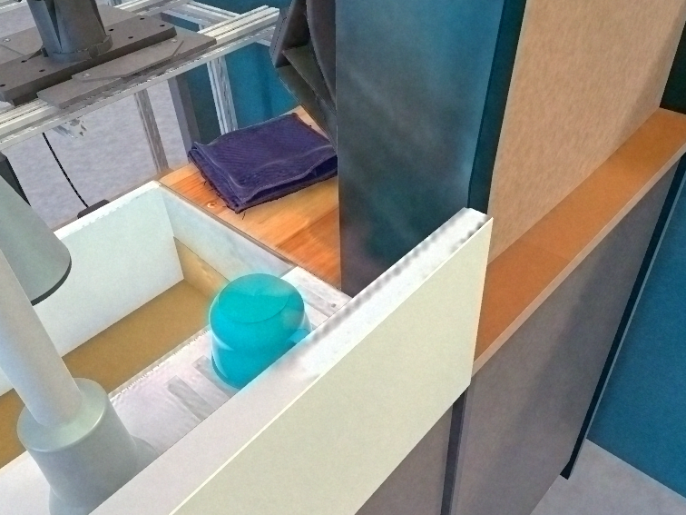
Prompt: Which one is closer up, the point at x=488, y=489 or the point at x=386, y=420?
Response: point at x=386, y=420

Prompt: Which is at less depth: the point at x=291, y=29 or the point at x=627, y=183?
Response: point at x=291, y=29

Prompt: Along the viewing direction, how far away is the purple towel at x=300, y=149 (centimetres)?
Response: 47

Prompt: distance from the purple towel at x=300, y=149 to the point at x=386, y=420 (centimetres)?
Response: 28

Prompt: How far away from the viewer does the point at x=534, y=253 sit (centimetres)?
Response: 38

